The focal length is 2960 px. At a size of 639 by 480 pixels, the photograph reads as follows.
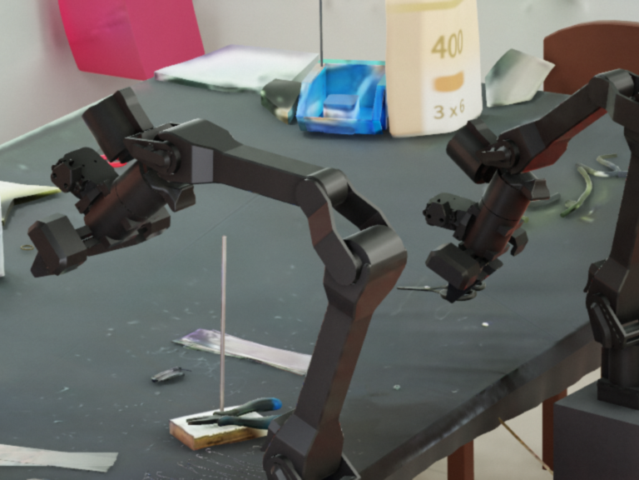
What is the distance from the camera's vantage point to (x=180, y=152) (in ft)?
10.332

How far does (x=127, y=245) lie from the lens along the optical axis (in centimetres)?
334.4

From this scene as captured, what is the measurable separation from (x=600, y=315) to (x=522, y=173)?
23.2 cm

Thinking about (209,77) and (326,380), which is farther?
(209,77)

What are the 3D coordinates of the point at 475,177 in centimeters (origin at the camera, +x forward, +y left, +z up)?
(378.4, -19.9, 8.0)

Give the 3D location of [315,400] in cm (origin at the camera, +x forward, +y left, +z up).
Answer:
(313.8, 0.4, -17.0)

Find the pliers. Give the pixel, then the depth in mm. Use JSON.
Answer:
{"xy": [230, 420], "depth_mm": 3569}

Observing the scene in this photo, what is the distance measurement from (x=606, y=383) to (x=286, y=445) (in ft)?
2.093

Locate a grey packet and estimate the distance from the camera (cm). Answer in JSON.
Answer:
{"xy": [517, 86], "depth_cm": 497.6}

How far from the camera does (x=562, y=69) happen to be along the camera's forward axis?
5.114 meters

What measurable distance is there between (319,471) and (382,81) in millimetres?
1716

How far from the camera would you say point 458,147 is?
3.796 m

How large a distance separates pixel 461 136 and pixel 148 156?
2.409 feet

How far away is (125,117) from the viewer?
10.542 ft

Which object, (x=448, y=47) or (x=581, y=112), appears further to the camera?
(x=448, y=47)

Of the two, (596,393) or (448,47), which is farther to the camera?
(448,47)

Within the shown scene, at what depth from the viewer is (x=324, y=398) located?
3129 millimetres

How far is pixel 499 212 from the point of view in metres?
3.760

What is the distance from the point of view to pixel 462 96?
480.1 centimetres

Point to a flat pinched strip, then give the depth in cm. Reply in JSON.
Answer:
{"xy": [31, 456], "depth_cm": 354.7}
